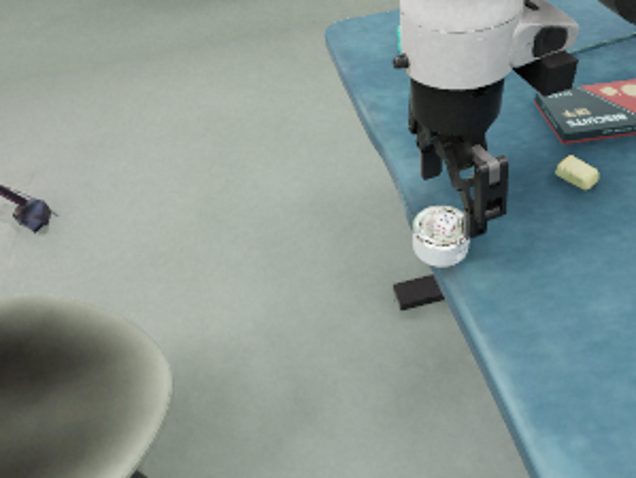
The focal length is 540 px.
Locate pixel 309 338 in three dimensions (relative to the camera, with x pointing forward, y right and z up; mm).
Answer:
(1368, -19, -246)

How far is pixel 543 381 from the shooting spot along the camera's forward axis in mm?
470

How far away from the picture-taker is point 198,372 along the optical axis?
134.4 cm

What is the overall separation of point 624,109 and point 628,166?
94mm

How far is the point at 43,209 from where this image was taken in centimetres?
174.2

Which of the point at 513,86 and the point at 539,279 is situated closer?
the point at 539,279

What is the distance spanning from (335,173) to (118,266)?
71.9cm

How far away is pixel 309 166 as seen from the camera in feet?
5.931

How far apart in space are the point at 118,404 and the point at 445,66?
67.7 cm

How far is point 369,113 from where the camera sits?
2.491 ft

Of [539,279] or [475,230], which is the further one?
[539,279]

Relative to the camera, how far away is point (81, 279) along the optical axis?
1.592 meters

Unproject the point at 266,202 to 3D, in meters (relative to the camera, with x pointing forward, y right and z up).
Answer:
(1.715, -0.159, 0.116)

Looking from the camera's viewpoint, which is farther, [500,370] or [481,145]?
[500,370]

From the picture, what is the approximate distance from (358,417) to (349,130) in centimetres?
104.5

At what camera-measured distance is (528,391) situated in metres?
0.465

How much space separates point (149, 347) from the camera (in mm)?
868
